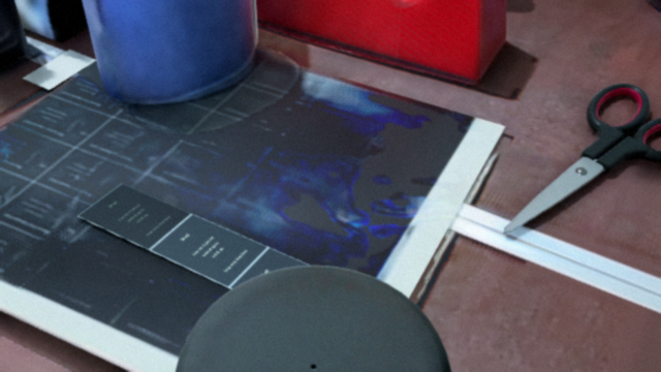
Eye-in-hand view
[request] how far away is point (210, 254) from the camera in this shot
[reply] 30.5 cm
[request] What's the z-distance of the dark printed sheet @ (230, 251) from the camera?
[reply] 30.7 cm
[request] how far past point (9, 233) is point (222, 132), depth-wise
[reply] 6.0 cm
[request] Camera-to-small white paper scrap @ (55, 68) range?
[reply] 41.5 cm
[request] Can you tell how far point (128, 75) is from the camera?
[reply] 38.1 cm
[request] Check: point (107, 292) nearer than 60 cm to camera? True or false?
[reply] true
